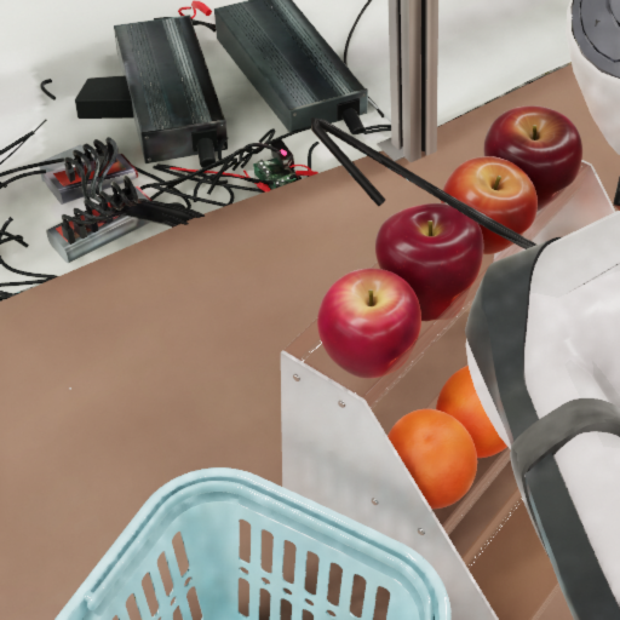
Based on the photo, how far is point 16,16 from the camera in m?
1.60

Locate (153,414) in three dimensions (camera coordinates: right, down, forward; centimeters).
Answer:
(-15.2, 10.2, 110.8)

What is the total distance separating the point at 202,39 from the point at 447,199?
106.9cm

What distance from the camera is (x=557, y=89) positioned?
146.7 centimetres

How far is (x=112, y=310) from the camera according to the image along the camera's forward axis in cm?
120.2

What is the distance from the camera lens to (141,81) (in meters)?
1.42

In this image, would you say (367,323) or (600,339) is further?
(367,323)

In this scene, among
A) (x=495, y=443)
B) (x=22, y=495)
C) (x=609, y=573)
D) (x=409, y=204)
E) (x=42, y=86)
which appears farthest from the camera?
(x=42, y=86)

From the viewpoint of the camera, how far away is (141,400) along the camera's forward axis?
44.11 inches

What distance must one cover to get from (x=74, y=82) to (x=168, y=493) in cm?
81.7

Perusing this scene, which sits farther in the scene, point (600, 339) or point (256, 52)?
point (256, 52)

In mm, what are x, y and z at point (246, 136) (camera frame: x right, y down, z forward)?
(-79, -216, 1416)

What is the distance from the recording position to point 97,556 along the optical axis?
1.00 meters

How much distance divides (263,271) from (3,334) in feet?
0.93

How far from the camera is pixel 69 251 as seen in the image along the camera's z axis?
124.9 cm

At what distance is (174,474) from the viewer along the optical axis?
106.1cm

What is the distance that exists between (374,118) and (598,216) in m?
0.46
